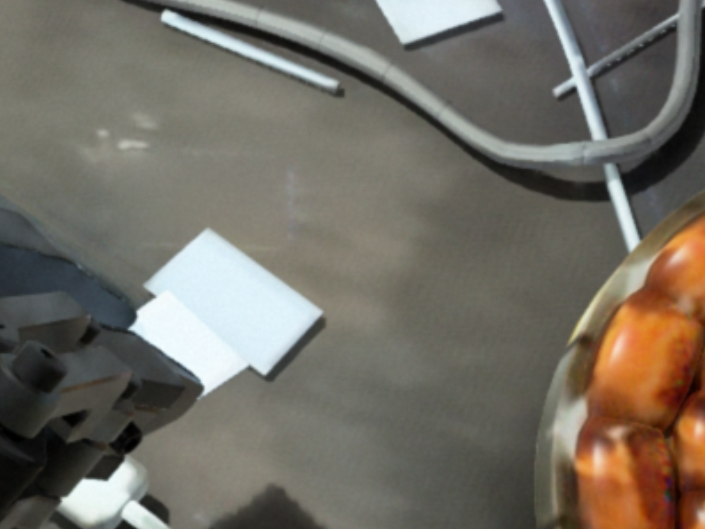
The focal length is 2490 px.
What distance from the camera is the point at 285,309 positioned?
48.5 cm

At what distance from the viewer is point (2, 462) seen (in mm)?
303

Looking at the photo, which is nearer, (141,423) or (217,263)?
(141,423)

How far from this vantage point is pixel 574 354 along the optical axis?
0.44 meters

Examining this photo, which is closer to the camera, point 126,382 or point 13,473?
point 13,473

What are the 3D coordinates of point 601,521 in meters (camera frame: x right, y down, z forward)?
(0.042, 0.044, 0.426)

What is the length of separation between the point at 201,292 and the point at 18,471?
0.18 metres

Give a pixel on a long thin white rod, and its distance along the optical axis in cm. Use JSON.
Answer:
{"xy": [579, 73], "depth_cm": 51.7}

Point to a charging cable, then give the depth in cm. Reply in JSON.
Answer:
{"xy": [93, 505], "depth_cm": 44.9}

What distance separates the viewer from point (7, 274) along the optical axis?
388 mm

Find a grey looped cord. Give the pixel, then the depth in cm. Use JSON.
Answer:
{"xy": [498, 148], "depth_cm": 50.3}

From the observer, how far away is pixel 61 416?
1.108ft

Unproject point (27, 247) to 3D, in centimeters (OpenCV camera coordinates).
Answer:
(-5.1, -0.3, 38.8)

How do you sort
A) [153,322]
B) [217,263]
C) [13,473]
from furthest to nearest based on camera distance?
[217,263] → [153,322] → [13,473]

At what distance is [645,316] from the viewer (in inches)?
17.21

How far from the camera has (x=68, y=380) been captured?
0.32 m

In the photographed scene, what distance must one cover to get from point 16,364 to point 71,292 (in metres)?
0.10

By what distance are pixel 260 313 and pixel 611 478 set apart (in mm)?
88

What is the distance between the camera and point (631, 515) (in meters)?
0.43

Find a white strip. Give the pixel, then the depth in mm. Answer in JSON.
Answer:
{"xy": [441, 2], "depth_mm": 528}

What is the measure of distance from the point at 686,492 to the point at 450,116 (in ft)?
0.35
